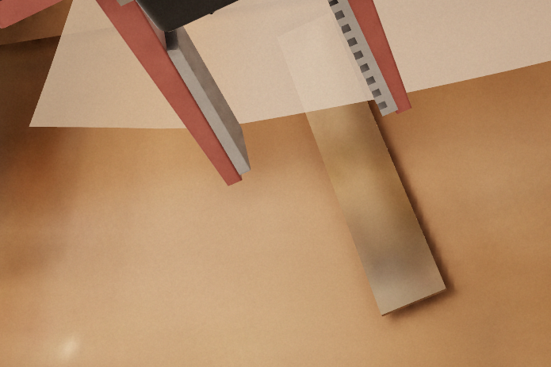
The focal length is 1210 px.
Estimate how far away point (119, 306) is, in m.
0.354
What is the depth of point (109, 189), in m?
0.380
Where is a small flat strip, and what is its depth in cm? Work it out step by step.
Location: (386, 238)
Edge pixels: (343, 214), (405, 190)
Size in the image = √((405 − 343)² + (214 − 190)²) = 66 px
Actual size ≈ 1.8 cm
Depth = focal length × actual size / size in the image = 1210 × 1.8 / 66 = 33.0 cm
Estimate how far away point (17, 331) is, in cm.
36.5
